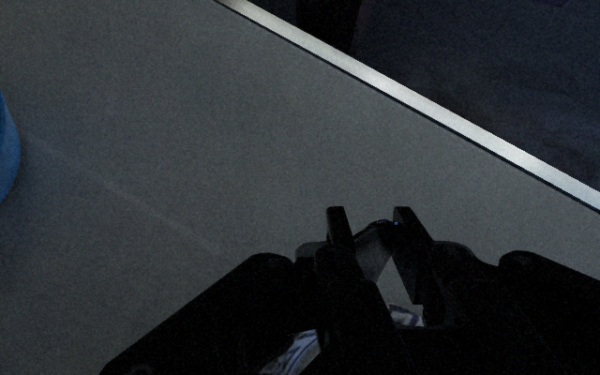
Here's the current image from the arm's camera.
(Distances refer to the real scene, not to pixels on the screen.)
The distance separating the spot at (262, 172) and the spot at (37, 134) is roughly 184 millimetres.
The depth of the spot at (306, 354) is 317 millimetres.
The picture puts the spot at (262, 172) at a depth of 343 millimetres.
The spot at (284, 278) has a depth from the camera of 114 millimetres.
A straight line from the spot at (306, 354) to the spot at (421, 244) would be 215 millimetres long.
